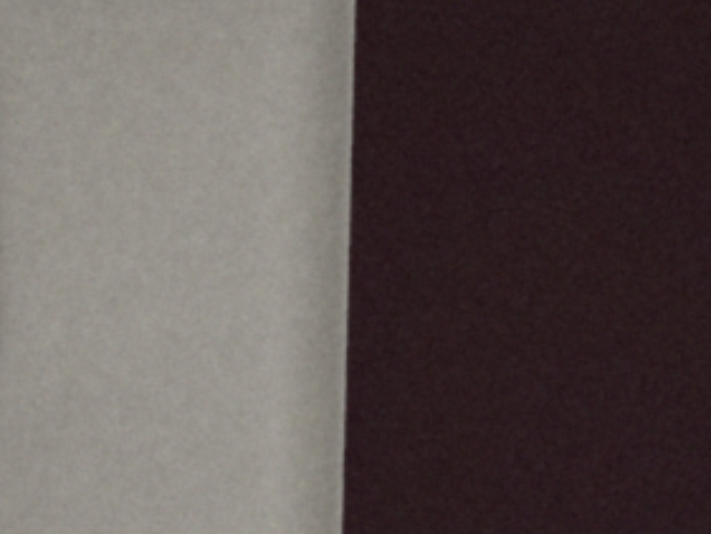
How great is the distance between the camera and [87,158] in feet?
1.427

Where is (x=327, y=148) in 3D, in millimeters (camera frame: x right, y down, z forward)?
(-11, -44, 456)

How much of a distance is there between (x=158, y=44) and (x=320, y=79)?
0.060m

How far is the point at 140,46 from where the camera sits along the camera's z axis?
43.1 centimetres

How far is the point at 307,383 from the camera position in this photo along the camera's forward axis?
1.517 ft

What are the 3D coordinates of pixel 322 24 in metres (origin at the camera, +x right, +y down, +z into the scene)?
(-0.013, -0.087, 0.447)

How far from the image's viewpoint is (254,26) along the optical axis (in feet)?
1.425

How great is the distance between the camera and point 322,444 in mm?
473

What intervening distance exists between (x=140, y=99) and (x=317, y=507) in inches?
6.75

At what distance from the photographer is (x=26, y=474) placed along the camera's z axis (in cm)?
45.0

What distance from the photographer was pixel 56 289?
17.35 inches

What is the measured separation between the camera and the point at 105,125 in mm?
434

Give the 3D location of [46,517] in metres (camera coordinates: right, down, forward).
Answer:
(-0.119, 0.096, 0.453)

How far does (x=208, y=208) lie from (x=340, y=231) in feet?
0.183

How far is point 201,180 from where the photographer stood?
440 millimetres
